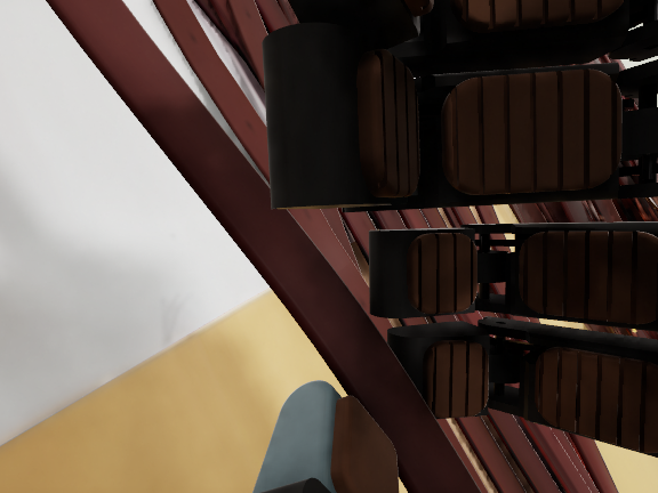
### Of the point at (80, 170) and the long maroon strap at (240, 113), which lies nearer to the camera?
the point at (80, 170)

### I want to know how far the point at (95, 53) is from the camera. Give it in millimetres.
87 millimetres

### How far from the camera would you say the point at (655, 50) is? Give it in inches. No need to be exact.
3 inches

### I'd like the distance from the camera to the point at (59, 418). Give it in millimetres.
133 millimetres

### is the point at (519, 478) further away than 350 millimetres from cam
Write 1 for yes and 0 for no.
0

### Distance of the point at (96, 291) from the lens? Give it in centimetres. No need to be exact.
15 centimetres

